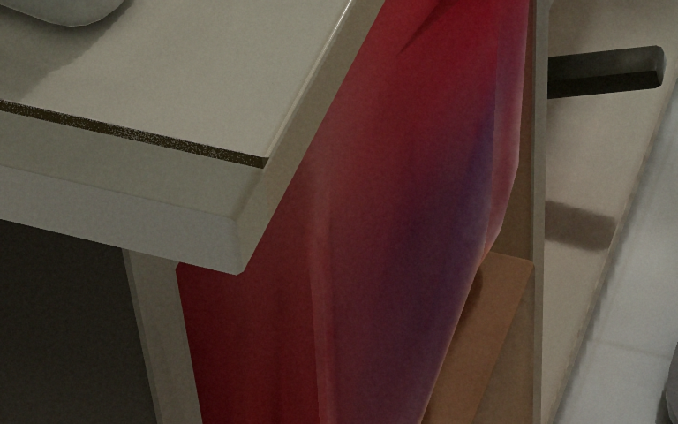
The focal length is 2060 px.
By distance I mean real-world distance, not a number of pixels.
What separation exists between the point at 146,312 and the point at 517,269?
432 millimetres

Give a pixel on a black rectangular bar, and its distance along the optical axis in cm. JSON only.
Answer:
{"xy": [579, 82], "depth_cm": 129.2}

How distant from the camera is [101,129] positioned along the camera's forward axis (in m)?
0.49

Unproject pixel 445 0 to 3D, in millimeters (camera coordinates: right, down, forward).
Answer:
(38, -76, 742)

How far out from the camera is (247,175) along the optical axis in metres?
0.48

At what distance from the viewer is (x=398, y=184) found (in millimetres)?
758

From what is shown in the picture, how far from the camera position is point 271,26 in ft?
1.70

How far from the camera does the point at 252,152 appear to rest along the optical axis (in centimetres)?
48.9

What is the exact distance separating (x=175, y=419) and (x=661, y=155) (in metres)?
0.98

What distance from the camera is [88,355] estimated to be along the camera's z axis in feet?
1.88

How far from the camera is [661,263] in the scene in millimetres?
1459

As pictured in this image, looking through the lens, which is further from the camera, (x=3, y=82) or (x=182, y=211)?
(x=3, y=82)

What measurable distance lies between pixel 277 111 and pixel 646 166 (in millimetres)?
1055

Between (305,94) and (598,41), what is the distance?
97.4 cm

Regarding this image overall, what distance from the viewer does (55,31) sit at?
20.57 inches

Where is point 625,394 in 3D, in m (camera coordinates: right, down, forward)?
(0.192, 0.122, 1.382)

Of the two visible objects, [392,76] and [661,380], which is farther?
[661,380]

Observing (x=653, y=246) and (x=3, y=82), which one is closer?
(x=3, y=82)
